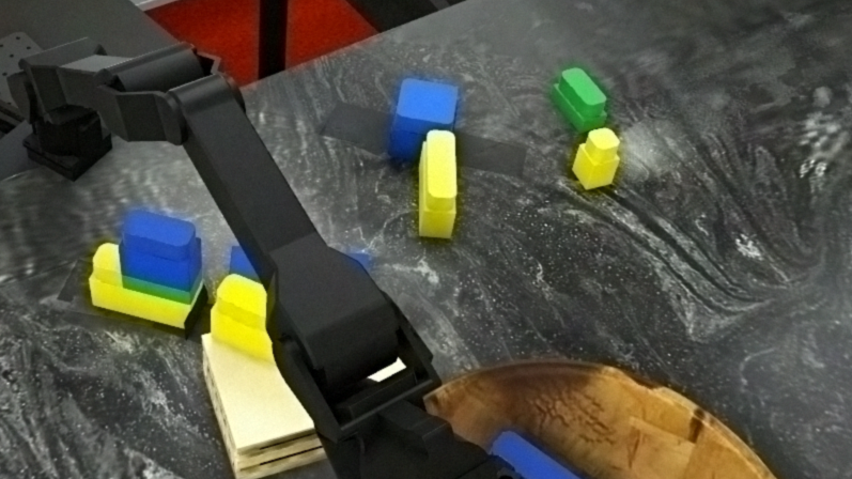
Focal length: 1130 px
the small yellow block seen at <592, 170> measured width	4.4 cm
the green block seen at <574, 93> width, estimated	4.8 cm
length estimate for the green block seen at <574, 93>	7.1 cm
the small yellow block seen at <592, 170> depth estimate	116.6 cm
